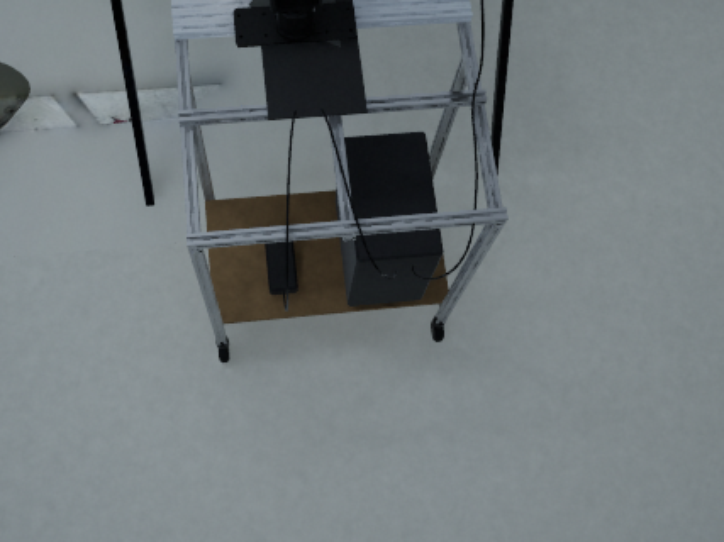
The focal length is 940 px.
Question: Distance of the spot at pixel [416, 166] from the lens?
(a) 3.1 feet
(b) 5.7 feet
Answer: b

Question: distance camera the spot at pixel [499, 116]
(a) 2.7 feet
(b) 11.6 feet
(c) 7.1 feet
(d) 4.4 feet
Answer: c

Question: How much distance lies between the spot at pixel [375, 197] and the spot at pixel [416, 166], point to point?
(a) 0.3 feet
(b) 0.2 feet
Answer: a

Question: Distance from the spot at pixel [334, 104] to the spot at pixel [277, 307]?
(a) 0.9 feet
(b) 1.9 feet
Answer: b

Question: For this image, determine the depth of the spot at pixel [321, 278].
(a) 9.8 feet
(b) 6.5 feet
Answer: b

Question: Please identify which of the spot at pixel [334, 104] and the spot at pixel [277, 307] is nearest the camera.
(a) the spot at pixel [277, 307]
(b) the spot at pixel [334, 104]
Answer: b

Question: does the spot at pixel [126, 49] sit further than 10 feet away from the lens
(a) No
(b) Yes
Answer: a

